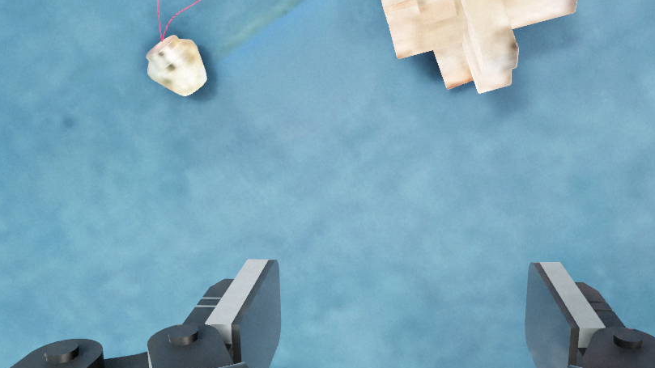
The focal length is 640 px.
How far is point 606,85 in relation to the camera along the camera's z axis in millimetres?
281

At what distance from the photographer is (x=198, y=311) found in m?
0.136

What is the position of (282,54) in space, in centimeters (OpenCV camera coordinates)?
(-2.0, -5.9, 29.2)

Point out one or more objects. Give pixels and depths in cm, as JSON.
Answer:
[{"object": "small golden bell", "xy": [179, 72], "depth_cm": 27.7}]

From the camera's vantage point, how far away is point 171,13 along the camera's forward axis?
293 mm

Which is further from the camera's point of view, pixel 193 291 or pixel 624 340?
pixel 193 291

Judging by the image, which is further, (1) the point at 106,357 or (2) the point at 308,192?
(1) the point at 106,357

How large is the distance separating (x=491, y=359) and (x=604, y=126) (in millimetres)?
129

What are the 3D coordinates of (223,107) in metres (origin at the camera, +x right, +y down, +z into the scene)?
(-0.047, -0.035, 0.300)

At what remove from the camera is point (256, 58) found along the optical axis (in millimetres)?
294

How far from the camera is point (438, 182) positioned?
0.299 meters

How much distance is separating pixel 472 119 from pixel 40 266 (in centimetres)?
22.1

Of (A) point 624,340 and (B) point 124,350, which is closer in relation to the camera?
(A) point 624,340

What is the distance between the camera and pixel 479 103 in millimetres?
288

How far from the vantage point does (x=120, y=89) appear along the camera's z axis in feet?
0.994

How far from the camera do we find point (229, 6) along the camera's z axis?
0.289 m

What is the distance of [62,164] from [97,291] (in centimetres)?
6.5

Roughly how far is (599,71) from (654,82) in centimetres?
2.6
